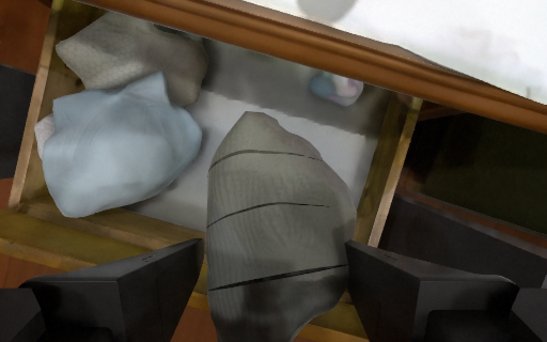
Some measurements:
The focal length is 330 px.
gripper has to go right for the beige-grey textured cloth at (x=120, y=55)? No
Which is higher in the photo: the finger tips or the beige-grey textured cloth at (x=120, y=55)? The beige-grey textured cloth at (x=120, y=55)
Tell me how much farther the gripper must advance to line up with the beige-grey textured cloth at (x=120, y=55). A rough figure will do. Around 21cm
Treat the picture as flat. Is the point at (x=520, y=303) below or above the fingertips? Below
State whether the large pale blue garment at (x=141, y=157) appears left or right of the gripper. Left
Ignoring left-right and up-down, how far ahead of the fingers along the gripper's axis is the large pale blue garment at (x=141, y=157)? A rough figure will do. Around 16cm
